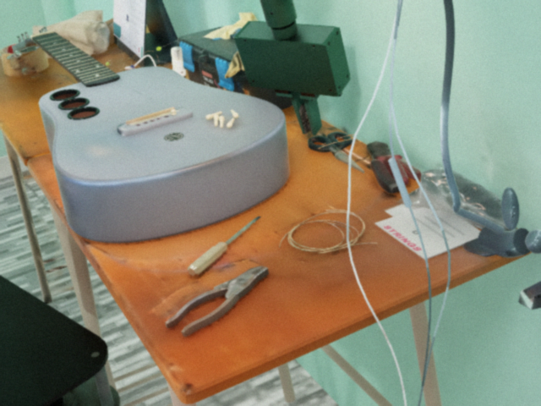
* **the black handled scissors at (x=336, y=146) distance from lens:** 1.189 m
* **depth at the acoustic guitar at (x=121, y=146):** 1.044 m
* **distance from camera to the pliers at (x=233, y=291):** 0.861 m
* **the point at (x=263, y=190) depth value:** 1.052 m
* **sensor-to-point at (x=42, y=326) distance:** 1.333 m
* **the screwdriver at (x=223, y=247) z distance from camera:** 0.950 m
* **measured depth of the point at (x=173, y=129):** 1.079 m
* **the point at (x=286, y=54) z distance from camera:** 1.105 m
